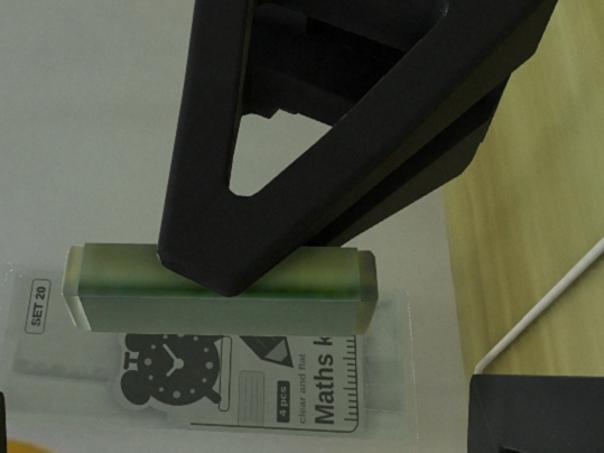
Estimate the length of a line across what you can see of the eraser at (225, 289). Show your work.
Actual size: about 5.0 cm
Edges: (61, 287), (378, 292)
Size in the image = sqrt((378 - 61)^2 + (292 - 287)^2) = 317 px
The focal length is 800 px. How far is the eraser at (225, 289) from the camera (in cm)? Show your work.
Depth = focal length * actual size / size in the image = 800 * 5.0 / 317 = 12.6 cm
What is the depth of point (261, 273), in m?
0.125
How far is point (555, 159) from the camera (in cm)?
39.2
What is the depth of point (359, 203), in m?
0.154
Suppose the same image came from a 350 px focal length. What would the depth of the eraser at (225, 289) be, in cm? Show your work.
Depth = focal length * actual size / size in the image = 350 * 5.0 / 317 = 5.5 cm
